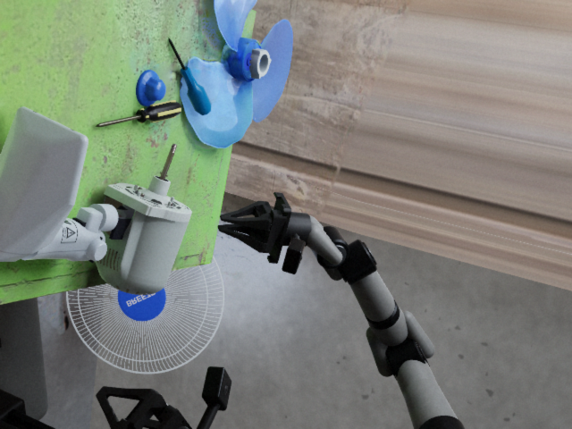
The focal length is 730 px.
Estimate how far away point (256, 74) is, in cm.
130.1
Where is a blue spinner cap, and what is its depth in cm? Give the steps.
Position in the image: (145, 85)
Edge pixels: (141, 73), (155, 100)
Apparent size = sqrt((155 - 141)^2 + (100 - 73)^2) = 30 px
True size ≈ 4.5 cm
Distance from the camera = focal length * true size / apparent size = 730 * 4.5 / 30 = 109.5 cm
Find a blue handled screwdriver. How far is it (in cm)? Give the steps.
Position in the image: (196, 93)
Edge pixels: (168, 37), (207, 114)
Apparent size = sqrt((207 - 168)^2 + (114 - 37)^2) = 86 px
True size ≈ 14.7 cm
Distance from the camera = focal length * true size / apparent size = 730 * 14.7 / 86 = 124.8 cm
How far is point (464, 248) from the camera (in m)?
1.635
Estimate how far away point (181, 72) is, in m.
1.168
